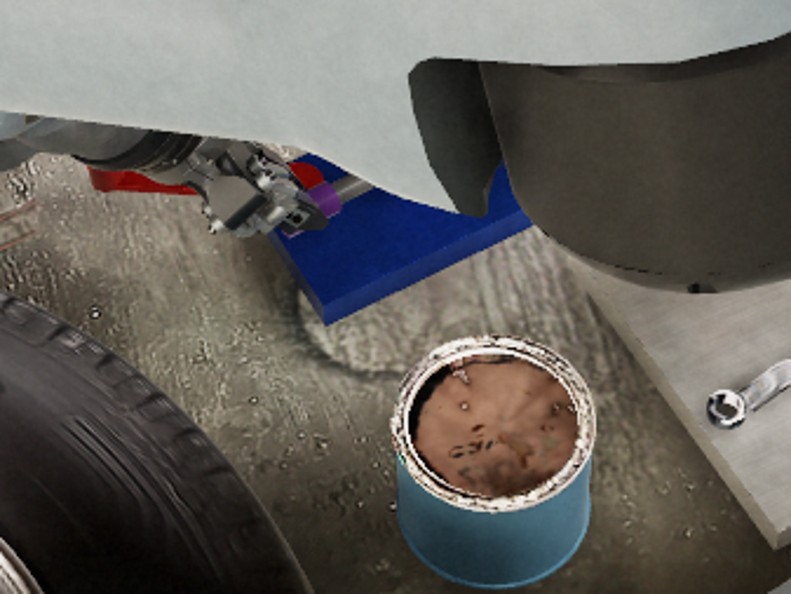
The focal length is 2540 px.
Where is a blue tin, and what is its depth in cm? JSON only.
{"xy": [524, 423], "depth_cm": 125.7}
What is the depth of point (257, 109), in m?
0.607
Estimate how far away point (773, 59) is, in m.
0.523
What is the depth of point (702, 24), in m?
0.515
